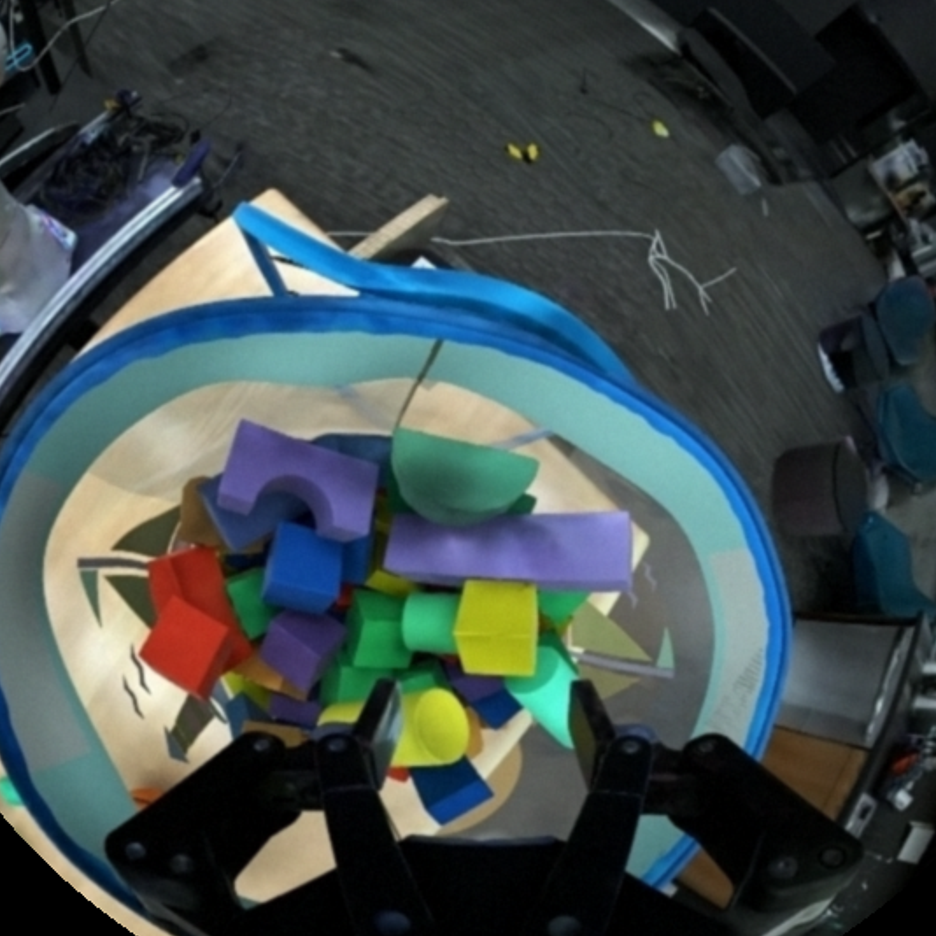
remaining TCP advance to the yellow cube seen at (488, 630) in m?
0.052 m
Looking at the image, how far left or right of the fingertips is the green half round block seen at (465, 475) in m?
0.010 m left
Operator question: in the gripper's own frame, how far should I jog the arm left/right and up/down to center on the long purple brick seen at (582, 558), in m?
0.046 m right, 0.034 m up
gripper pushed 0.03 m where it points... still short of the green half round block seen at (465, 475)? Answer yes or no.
Yes
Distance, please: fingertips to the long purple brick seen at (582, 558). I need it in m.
0.085 m
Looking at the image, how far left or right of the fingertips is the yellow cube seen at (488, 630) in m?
0.001 m right
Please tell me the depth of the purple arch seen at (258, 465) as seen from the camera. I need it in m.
0.176 m
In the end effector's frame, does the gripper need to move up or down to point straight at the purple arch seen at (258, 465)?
Up
